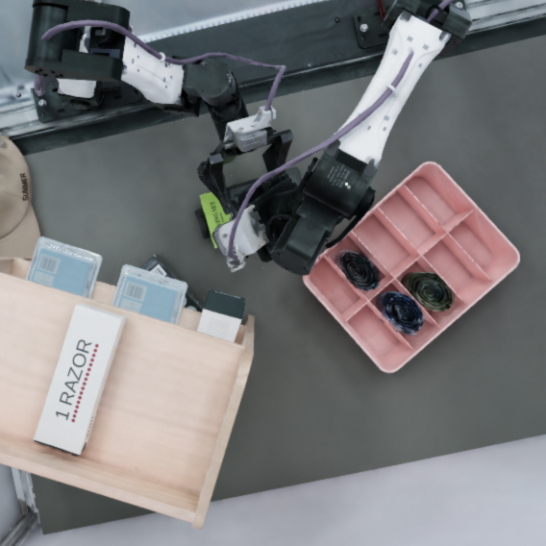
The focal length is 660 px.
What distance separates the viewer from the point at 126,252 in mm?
1218

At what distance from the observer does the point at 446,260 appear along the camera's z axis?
1.234m

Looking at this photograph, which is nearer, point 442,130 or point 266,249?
point 266,249

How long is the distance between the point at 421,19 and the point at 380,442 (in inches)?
30.13

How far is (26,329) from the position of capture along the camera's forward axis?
0.787m

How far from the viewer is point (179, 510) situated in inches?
29.36

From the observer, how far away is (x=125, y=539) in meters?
1.140

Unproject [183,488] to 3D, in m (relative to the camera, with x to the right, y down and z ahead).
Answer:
(-0.110, 0.261, 0.802)

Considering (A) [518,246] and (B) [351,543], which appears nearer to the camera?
(B) [351,543]

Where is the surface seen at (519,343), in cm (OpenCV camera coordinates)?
(44.5, 12.7, 124.7)

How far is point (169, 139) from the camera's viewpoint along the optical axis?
47.75 inches

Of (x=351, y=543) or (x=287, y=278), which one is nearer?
(x=351, y=543)

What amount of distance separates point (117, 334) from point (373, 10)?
2.604ft

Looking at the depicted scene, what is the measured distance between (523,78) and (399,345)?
1.757 feet

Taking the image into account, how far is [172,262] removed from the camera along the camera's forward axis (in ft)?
4.009

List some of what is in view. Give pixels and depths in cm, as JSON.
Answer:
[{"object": "white razor box", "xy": [81, 394], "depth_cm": 75.7}]

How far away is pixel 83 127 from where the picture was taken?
3.996 feet

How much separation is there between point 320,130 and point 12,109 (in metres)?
0.580
